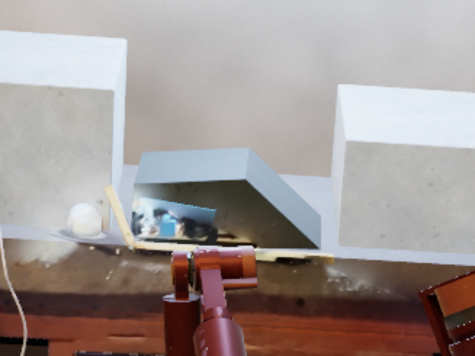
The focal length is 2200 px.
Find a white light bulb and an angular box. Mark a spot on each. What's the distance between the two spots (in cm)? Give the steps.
White light bulb: at (92, 227), depth ≈ 323.8 cm
Angular box: at (191, 183), depth ≈ 320.5 cm
Offset in the image plane ≈ 16.0 cm
Depth offset = 323.8 − 320.5 = 3.3 cm
Distance = √(offset in the image plane² + depth offset²) = √(16.0² + 3.3²) = 16.3 cm
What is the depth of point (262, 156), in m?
3.73
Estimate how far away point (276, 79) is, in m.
3.67
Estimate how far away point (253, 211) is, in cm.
322.4
